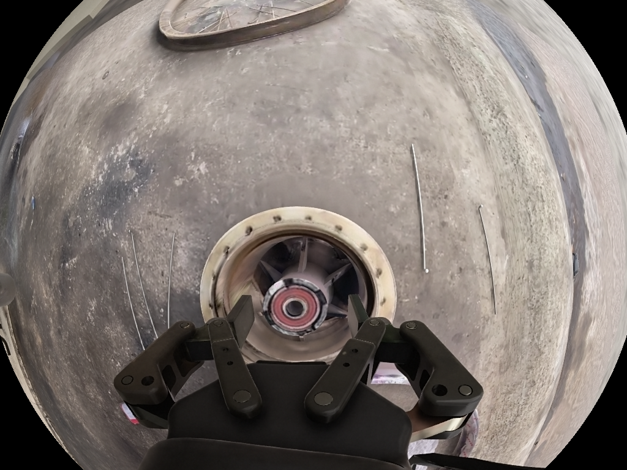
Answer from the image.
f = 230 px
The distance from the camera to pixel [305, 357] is 184 mm.
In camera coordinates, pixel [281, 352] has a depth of 190 mm.
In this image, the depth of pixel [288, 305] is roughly 165 mm.
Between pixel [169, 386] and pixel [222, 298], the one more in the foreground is pixel [169, 386].
